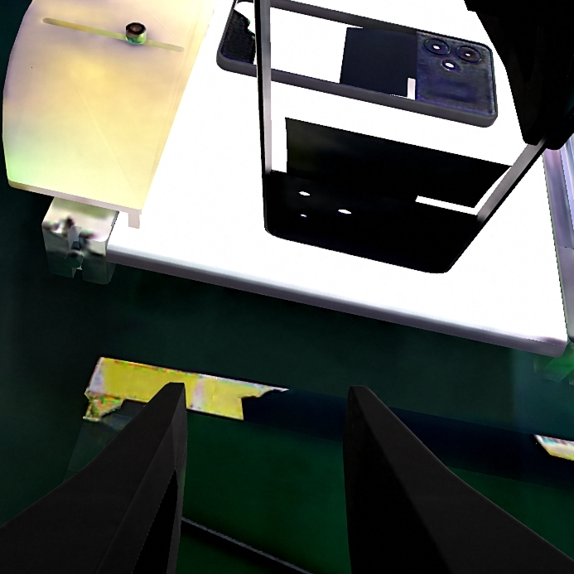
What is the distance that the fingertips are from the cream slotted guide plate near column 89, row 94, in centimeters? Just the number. 27.1
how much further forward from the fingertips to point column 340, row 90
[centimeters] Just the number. 30.5
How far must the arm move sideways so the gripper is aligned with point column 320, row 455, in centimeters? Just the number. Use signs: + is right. +3.2
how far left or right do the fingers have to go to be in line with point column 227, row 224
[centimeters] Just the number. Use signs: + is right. -1.8
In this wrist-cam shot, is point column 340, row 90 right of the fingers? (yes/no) Yes.
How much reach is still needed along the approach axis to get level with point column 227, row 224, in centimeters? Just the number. 20.5
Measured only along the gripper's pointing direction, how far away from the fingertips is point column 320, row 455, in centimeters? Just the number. 18.2
